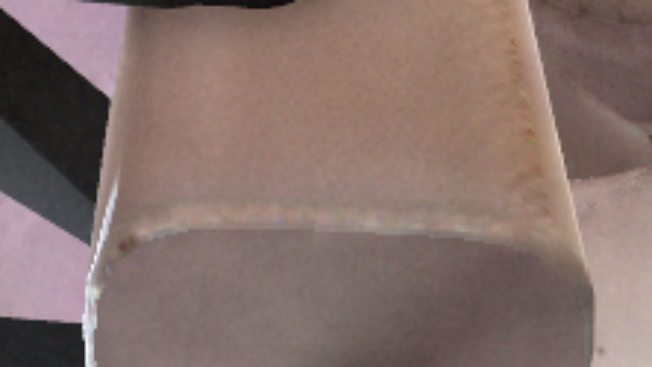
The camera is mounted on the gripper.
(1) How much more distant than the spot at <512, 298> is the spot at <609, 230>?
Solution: 21.3 cm
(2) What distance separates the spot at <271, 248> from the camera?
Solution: 6.6 cm
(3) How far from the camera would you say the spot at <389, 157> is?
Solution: 6.9 cm
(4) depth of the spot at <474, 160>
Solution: 7.0 cm
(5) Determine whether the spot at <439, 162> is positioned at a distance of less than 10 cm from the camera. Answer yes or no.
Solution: yes
